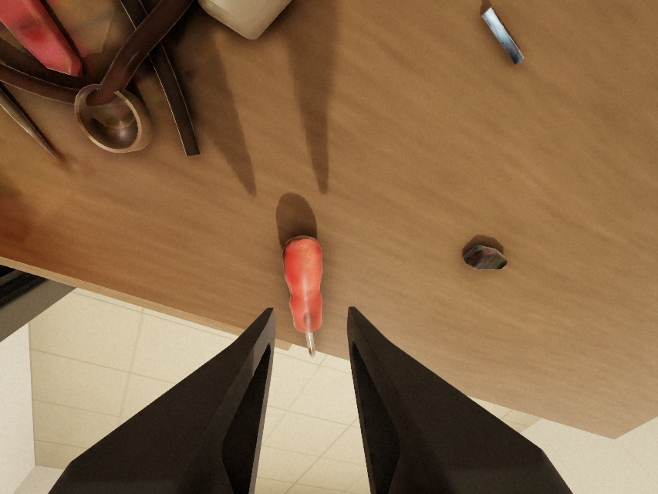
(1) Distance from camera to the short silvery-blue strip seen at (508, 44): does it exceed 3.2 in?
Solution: Yep.
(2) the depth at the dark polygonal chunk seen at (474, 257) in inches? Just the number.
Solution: 5.9
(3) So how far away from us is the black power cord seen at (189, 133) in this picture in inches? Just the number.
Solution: 4.2
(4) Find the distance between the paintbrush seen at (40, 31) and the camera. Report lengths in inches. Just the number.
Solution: 3.3
